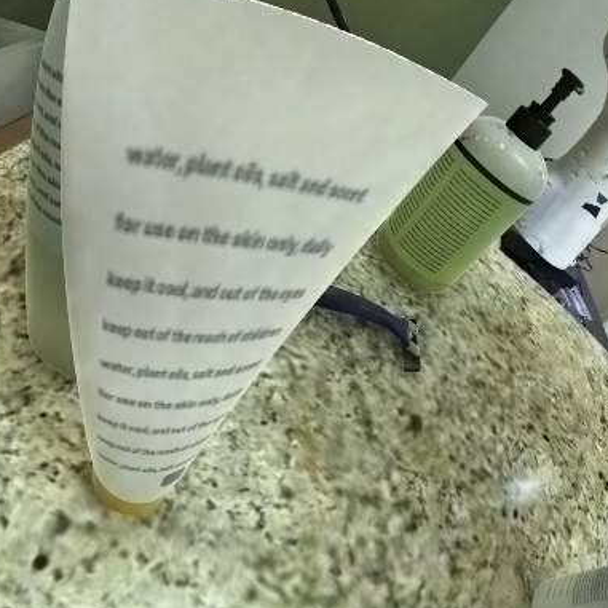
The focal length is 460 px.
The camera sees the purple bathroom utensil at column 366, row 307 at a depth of 25.2 centimeters.
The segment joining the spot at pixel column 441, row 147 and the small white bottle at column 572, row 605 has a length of 23.1 centimeters.
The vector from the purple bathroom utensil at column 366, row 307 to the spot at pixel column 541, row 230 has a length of 48.8 centimeters.
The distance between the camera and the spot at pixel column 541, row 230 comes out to 60.9 centimeters.
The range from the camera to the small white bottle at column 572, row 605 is 16.9 centimeters.
